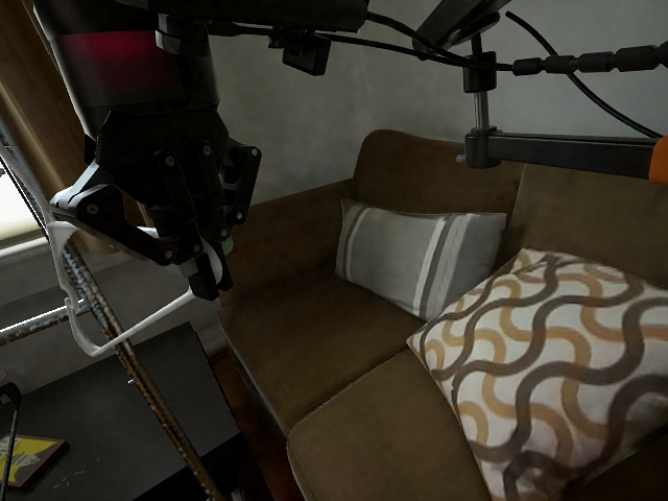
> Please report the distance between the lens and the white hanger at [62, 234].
35.2 cm
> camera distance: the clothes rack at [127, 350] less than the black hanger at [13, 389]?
Yes
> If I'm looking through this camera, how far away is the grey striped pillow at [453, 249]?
95.7 cm
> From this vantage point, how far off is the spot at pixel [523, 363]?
61.4 cm
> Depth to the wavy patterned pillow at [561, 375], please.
56.5 cm
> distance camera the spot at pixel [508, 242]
96.7 cm
